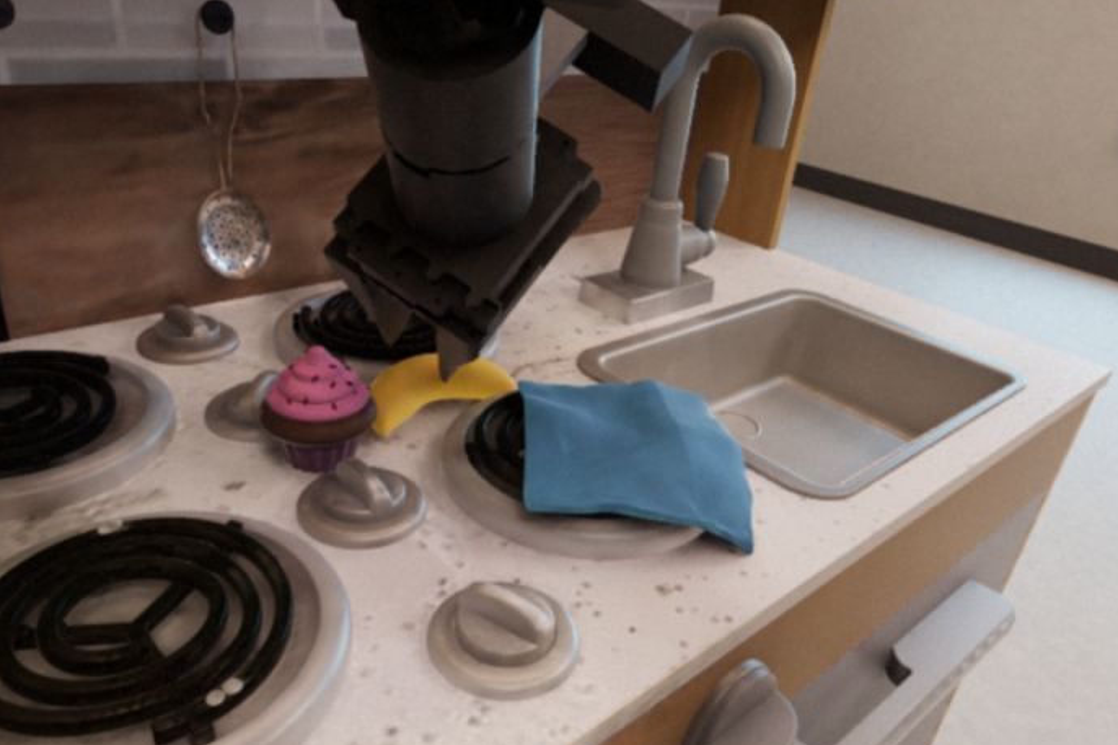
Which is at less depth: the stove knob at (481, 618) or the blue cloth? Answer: the stove knob
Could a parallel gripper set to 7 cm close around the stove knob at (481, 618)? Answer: yes
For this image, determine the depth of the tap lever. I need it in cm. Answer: about 59.9 cm
